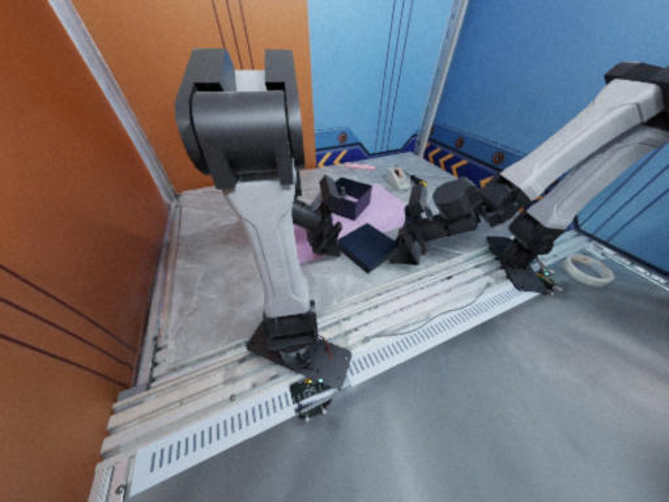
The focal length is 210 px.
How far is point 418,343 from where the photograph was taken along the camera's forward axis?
16.93 inches

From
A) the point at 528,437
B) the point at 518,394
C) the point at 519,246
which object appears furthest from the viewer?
the point at 519,246

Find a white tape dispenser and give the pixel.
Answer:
(397, 173)

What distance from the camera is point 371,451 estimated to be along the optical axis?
324 mm

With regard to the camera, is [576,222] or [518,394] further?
[576,222]

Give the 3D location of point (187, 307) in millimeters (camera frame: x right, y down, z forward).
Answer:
(-333, 129, 485)

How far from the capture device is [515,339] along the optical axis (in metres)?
0.447

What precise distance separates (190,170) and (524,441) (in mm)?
1167

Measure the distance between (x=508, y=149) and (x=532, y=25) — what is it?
1.135ft

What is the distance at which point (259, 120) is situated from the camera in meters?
0.161

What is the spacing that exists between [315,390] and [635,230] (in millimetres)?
922

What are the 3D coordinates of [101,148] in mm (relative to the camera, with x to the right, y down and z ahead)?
(-507, -223, 465)

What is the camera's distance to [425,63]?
36.03 inches

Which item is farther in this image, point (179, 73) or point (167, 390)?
point (179, 73)

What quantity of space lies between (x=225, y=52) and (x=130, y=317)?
53.8 cm

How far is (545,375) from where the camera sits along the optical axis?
1.308ft

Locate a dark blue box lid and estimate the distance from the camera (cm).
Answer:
(369, 256), 56.3 cm

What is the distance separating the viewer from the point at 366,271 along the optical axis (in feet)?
1.826

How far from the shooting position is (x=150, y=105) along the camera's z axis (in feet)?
2.219
